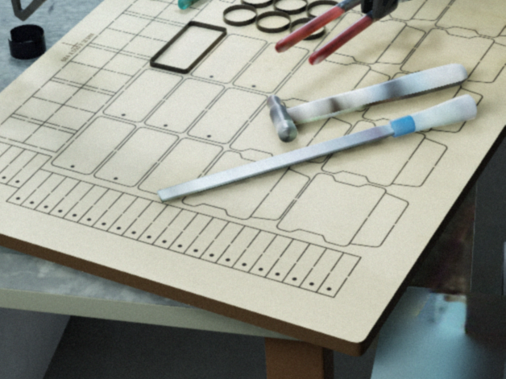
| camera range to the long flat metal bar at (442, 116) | 1.57 metres |
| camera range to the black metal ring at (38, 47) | 1.82 metres |
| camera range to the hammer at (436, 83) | 1.62 metres |
